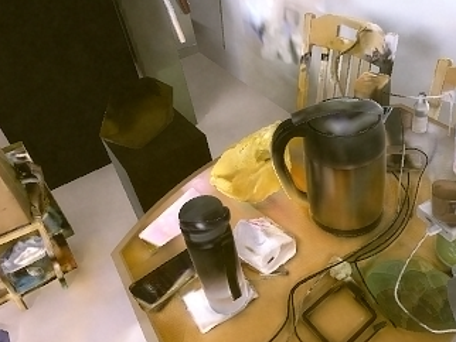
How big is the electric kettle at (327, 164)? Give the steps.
Actual span ≈ 20.7 cm
Edge pixels: (272, 160), (386, 169)
Apparent span = √((386 - 272)² + (169 - 160)²) = 114 px
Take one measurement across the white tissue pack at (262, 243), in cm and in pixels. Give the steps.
Actual span ≈ 11.1 cm
Edge pixels: (236, 224), (285, 260)
Apparent span = √((285 - 236)² + (260 - 224)²) = 61 px
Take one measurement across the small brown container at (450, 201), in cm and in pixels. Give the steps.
Actual span ≈ 6.5 cm
Edge pixels: (450, 179), (450, 222)
Apparent span = 222 - 179 = 43 px
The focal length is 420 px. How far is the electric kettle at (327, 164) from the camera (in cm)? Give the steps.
Depth = focal length × actual span / apparent span = 420 × 20.7 / 114 = 76.3 cm
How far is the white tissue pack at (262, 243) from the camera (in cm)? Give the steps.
Depth = focal length × actual span / apparent span = 420 × 11.1 / 61 = 76.4 cm
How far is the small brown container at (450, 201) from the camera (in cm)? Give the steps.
Depth = focal length × actual span / apparent span = 420 × 6.5 / 43 = 63.5 cm
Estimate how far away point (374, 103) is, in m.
0.724
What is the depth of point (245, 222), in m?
0.768
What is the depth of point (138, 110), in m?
1.353
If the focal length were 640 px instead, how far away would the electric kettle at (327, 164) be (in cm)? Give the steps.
Depth = focal length × actual span / apparent span = 640 × 20.7 / 114 = 116.2 cm
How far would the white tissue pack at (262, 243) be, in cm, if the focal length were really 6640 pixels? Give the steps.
Depth = focal length × actual span / apparent span = 6640 × 11.1 / 61 = 1208.3 cm
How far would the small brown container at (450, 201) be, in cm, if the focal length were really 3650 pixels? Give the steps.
Depth = focal length × actual span / apparent span = 3650 × 6.5 / 43 = 551.7 cm
